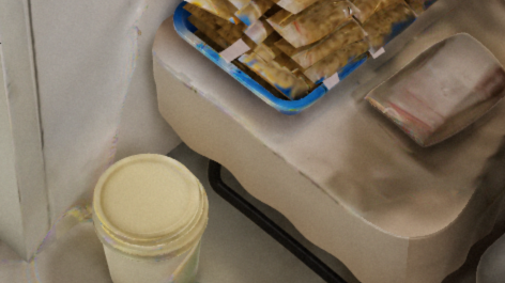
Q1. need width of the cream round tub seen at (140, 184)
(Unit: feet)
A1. 0.4 ft

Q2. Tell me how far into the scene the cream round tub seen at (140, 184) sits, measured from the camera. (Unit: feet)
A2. 7.8 ft

